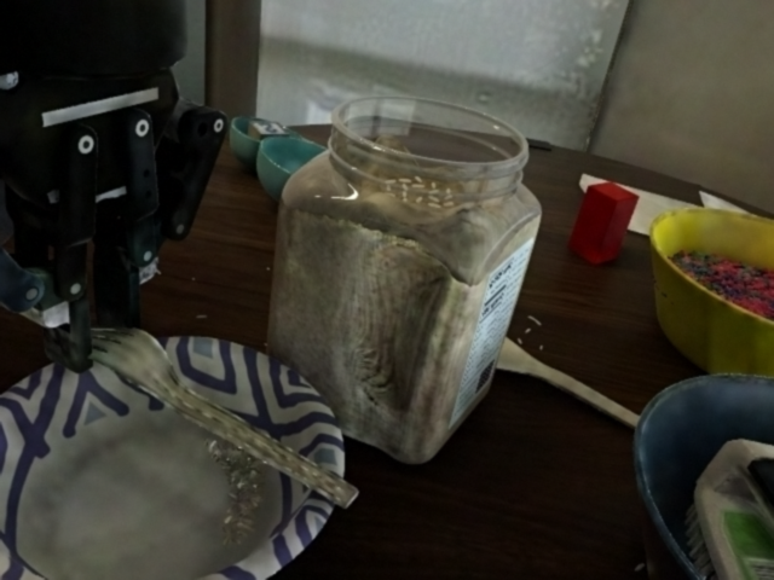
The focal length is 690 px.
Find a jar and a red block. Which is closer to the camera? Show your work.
Jar: at (472, 215), depth ≈ 28.2 cm
Red block: at (616, 213), depth ≈ 53.5 cm
Compare the depths: 28.2 < 53.5
Closer: jar
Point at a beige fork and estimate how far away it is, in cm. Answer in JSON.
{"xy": [148, 355], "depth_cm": 28.8}
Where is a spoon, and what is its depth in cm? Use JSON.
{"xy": [517, 360], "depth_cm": 41.5}
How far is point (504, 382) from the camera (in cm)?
40.5
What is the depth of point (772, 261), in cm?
51.9
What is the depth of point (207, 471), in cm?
31.1
